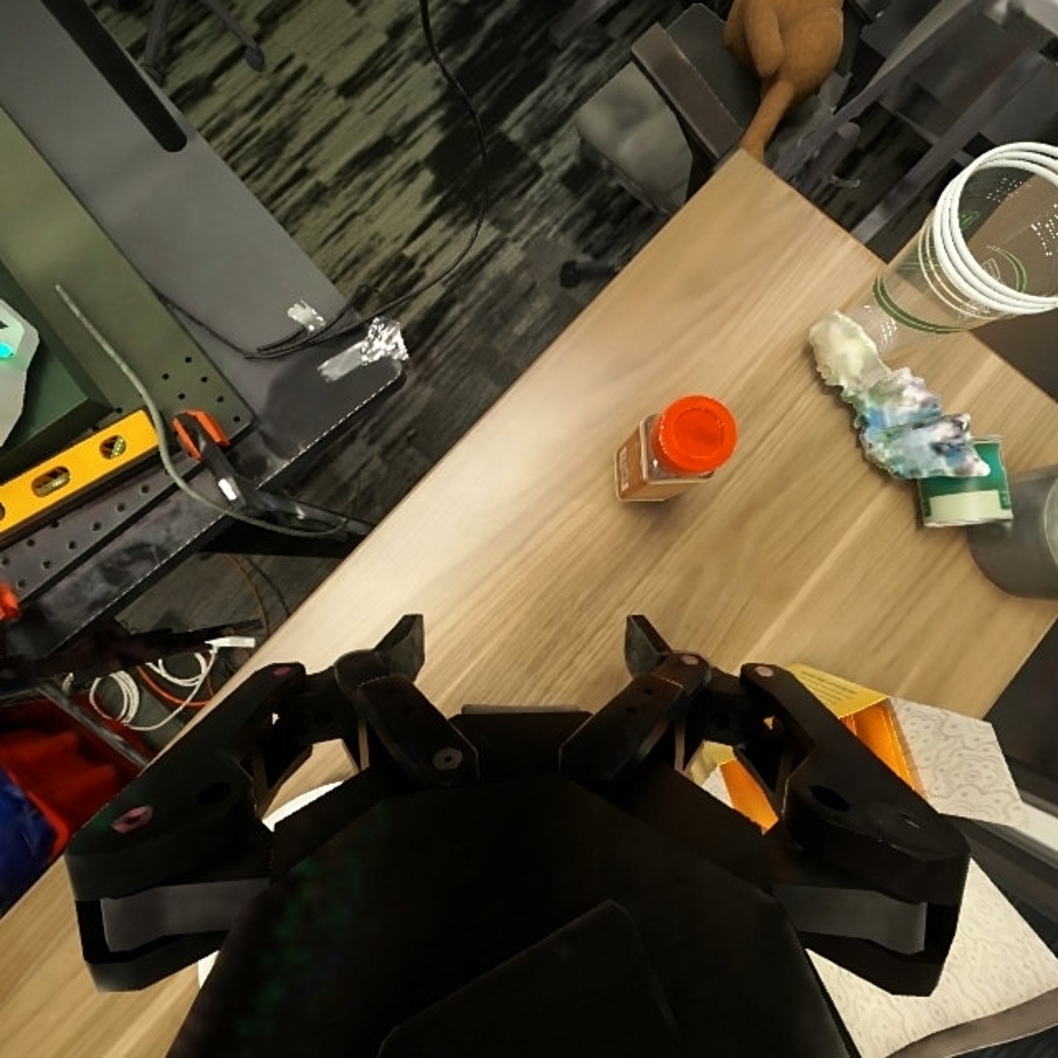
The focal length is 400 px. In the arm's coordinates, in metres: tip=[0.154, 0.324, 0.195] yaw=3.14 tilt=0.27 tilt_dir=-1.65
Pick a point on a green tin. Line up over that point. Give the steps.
Green tin: at (964, 500)
Spot straight below the gripper: (522, 598)
Error right in the picture ≈ 0.318 m
Error up in the picture ≈ 0.073 m
Picture right, in the arm's axes = (cos(yaw), sin(yaw)) = (cos(3.14), sin(3.14)) = (-1.000, 0.002)
Picture up, in the arm's axes = (-sin(yaw), cos(yaw)) = (-0.002, -1.000)
Move = error right × picture right + error up × picture up = 0.318 × (-1.000, 0.002) + 0.073 × (-0.002, -1.000) = (-0.318, -0.072) m
Goal = tip + move = (0.154, 0.324) + (-0.318, -0.072) = (-0.164, 0.252) m
Distance to move = √((-0.318)² + (-0.072)²) = 0.326 m
Lined up before moving (within 0.02 m)? 0.326 ≥ 0.02, so no
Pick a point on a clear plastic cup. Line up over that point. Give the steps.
Clear plastic cup: at (936, 309)
Spot straight below the gripper: (522, 598)
Error right in the picture ≈ 0.261 m
Error up in the picture ≈ 0.185 m
Picture right, in the arm's axes = (cos(yaw), sin(yaw)) = (cos(3.14), sin(3.14)) = (-1.000, 0.002)
Picture up, in the arm's axes = (-sin(yaw), cos(yaw)) = (-0.002, -1.000)
Move = error right × picture right + error up × picture up = 0.261 × (-1.000, 0.002) + 0.185 × (-0.002, -1.000) = (-0.261, -0.184) m
Goal = tip + move = (0.154, 0.324) + (-0.261, -0.184) = (-0.107, 0.140) m
Distance to move = √((-0.261)² + (-0.184)²) = 0.319 m
Lined up before moving (within 0.02 m)? 0.319 ≥ 0.02, so no
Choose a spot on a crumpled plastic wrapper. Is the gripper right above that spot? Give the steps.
Crumpled plastic wrapper: at (905, 430)
Spot straight below the gripper: (522, 598)
Error right in the picture ≈ 0.285 m
Error up in the picture ≈ 0.125 m
Picture right, in the arm's axes = (cos(yaw), sin(yaw)) = (cos(3.14), sin(3.14)) = (-1.000, 0.002)
Picture up, in the arm's axes = (-sin(yaw), cos(yaw)) = (-0.002, -1.000)
Move = error right × picture right + error up × picture up = 0.285 × (-1.000, 0.002) + 0.125 × (-0.002, -1.000) = (-0.285, -0.124) m
Goal = tip + move = (0.154, 0.324) + (-0.285, -0.124) = (-0.131, 0.200) m
Distance to move = √((-0.285)² + (-0.124)²) = 0.311 m
Lined up (within 0.02 m)? 0.311 ≥ 0.02, so no
